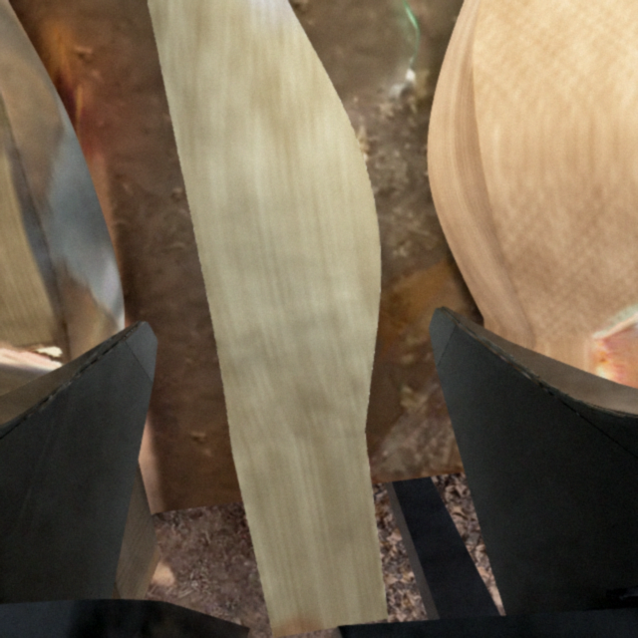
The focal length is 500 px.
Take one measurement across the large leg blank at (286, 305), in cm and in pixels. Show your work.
Actual size ≈ 6.1 cm
Edges: (211, 320), (380, 288)
Size in pixels = sqrt((380 - 211)^2 + (320 - 288)^2) = 172 px
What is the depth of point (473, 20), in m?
0.164
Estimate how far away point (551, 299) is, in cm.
17.7
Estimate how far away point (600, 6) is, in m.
0.160
